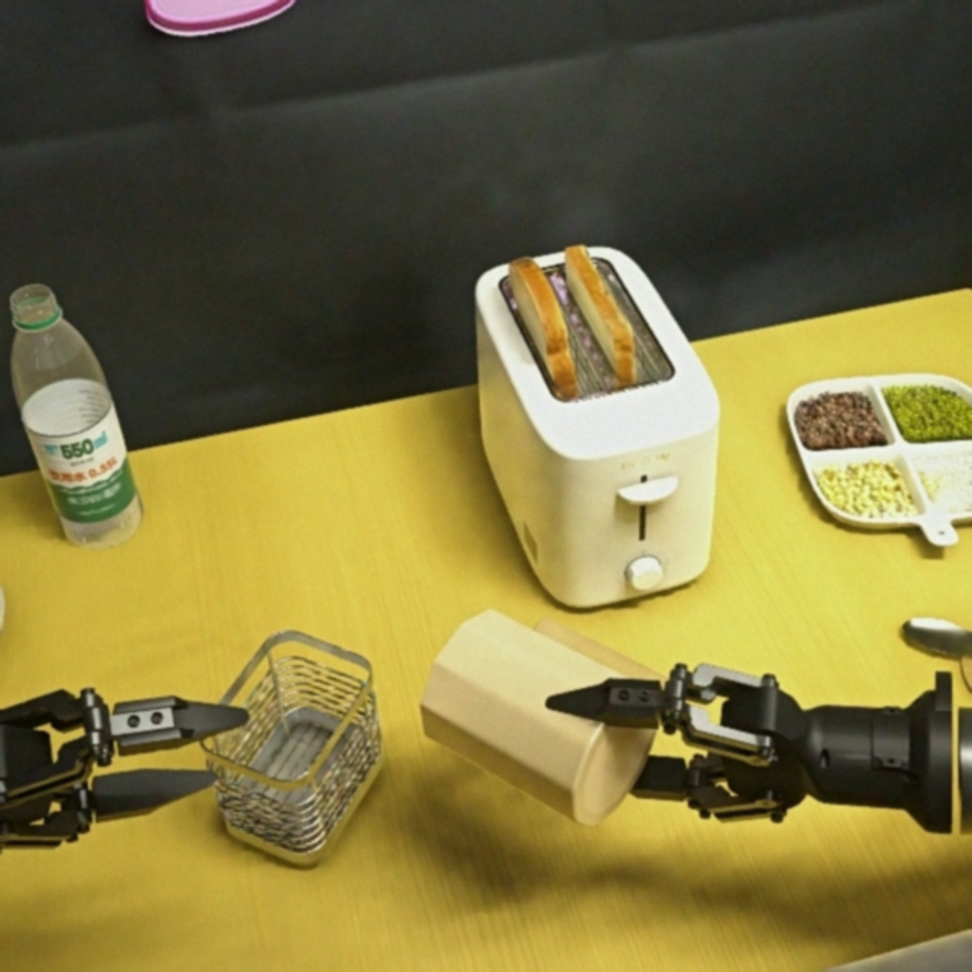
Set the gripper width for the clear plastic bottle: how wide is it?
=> 2.5 in
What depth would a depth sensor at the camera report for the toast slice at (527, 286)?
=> 36.2 in
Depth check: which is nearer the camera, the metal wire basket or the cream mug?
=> The cream mug
